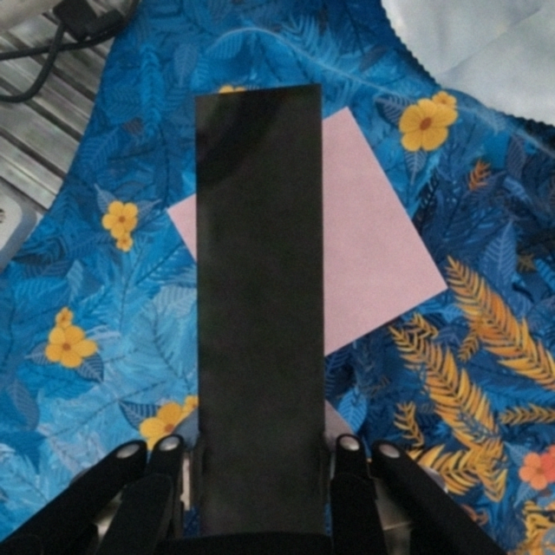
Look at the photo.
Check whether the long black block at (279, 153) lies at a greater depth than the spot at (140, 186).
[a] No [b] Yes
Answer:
a
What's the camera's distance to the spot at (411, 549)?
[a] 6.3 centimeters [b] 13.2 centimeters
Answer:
a
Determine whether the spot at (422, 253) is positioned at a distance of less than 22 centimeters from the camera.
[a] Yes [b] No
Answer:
a
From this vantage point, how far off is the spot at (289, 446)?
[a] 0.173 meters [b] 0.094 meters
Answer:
b
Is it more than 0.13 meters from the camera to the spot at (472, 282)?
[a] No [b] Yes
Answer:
b
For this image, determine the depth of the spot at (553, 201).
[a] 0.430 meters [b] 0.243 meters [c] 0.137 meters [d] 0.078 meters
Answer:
b
